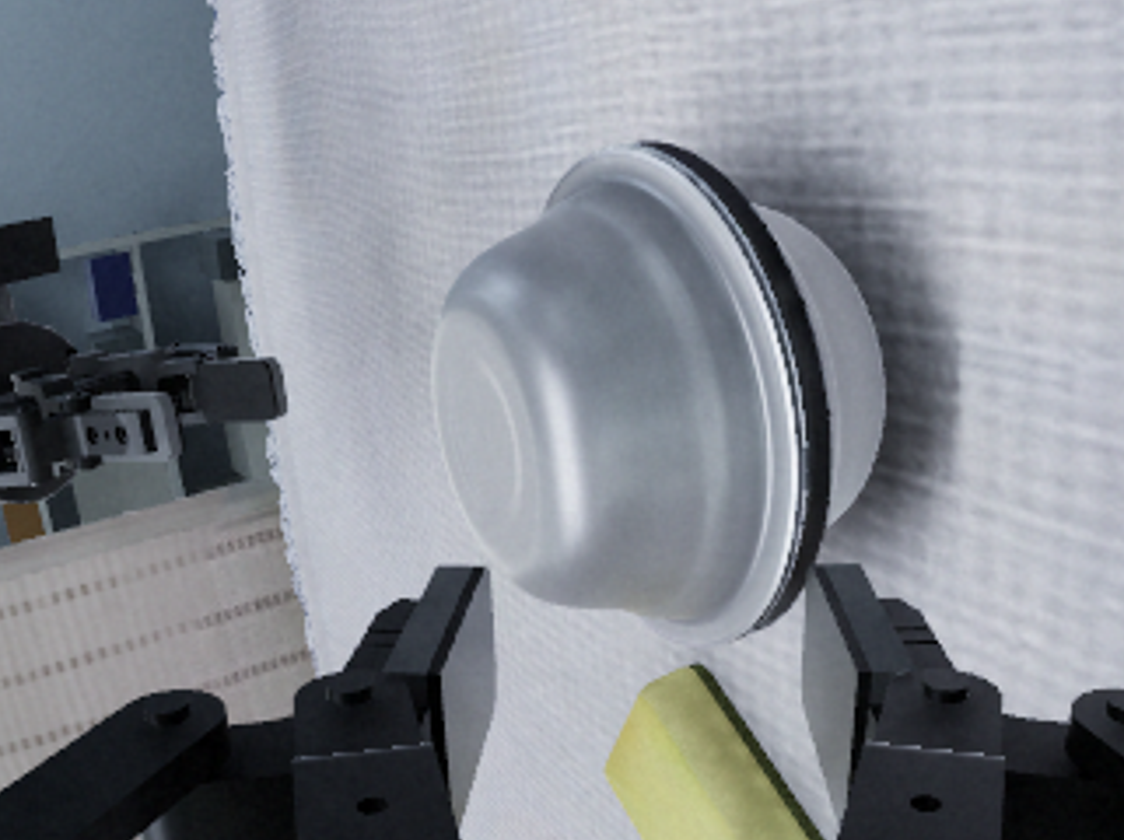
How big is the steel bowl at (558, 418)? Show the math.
Real span ≈ 13.0 cm
Opposite edges: (565, 172), (658, 636)
Apparent span = √((658 − 565)² + (636 − 172)²) = 473 px
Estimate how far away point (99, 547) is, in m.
1.009
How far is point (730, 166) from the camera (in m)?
0.330
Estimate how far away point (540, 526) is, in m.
0.264
